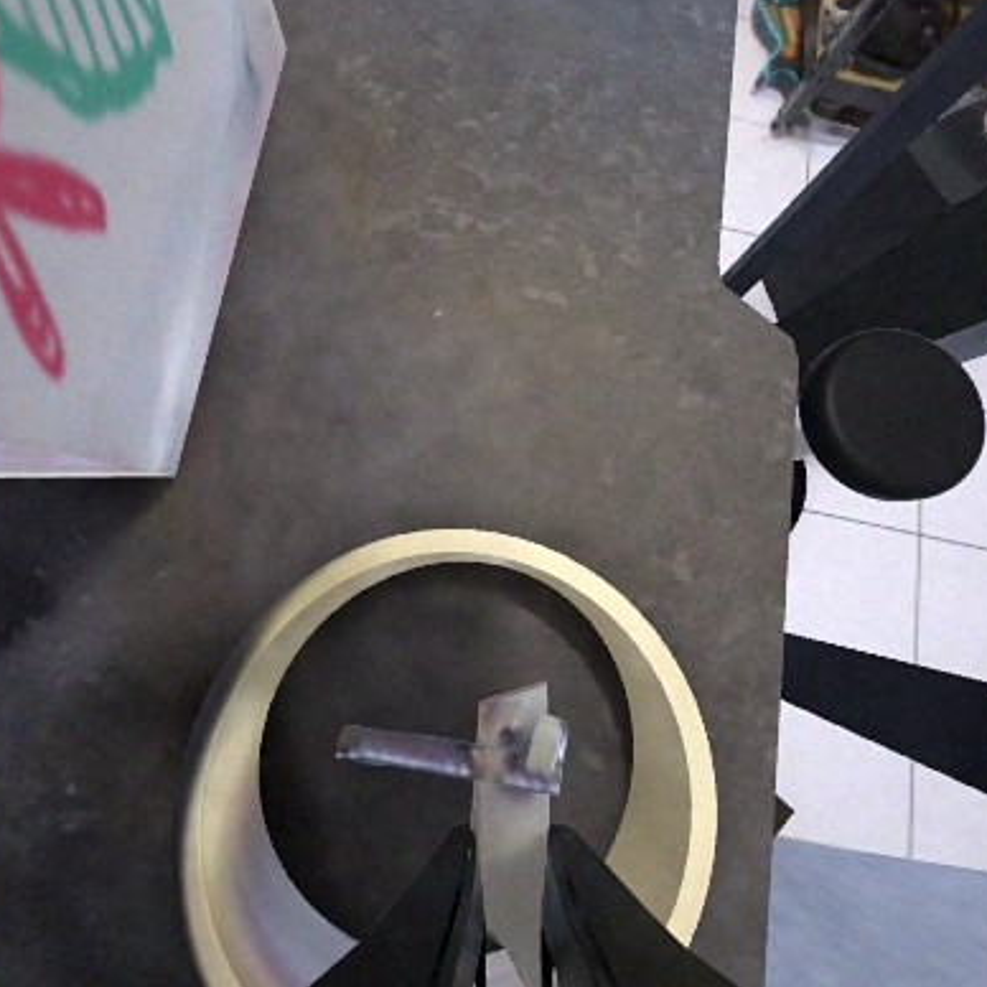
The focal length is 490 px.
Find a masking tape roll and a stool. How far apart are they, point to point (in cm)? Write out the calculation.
Masking tape roll: pixel (672, 828), depth ≈ 9.5 cm
Stool: pixel (891, 413), depth ≈ 56.3 cm
Offset across the image ≈ 43.9 cm
Depth offset = 56.3 − 9.5 = 46.8 cm
Distance = √(offset across the image² + depth offset²) = √(43.9² + 46.8²) = 64.2 cm
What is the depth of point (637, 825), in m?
0.11
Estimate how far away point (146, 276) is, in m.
0.10
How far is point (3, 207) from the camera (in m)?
0.07
